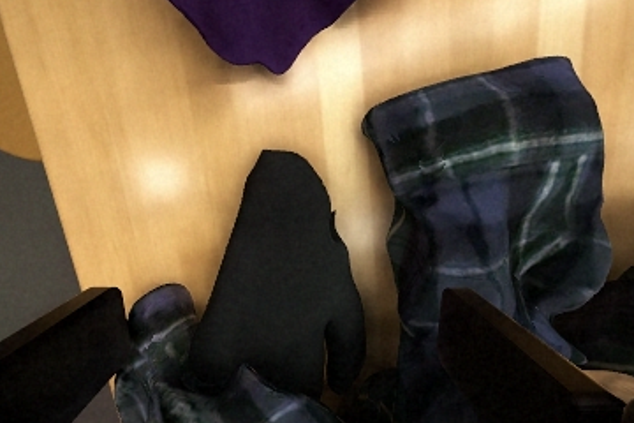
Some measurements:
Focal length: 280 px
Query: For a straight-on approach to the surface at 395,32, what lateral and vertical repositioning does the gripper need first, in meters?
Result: Translate 0.06 meters right and 0.11 meters up.
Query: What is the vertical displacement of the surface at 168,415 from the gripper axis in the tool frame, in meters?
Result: 0.08 meters down.
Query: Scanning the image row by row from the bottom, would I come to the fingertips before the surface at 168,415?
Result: No.
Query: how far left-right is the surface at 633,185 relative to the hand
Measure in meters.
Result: Should be 0.22 meters right.
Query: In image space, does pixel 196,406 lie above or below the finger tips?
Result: In the photo, pixel 196,406 is below the finger tips.
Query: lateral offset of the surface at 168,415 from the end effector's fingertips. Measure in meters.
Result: For the surface at 168,415: 0.06 meters left.
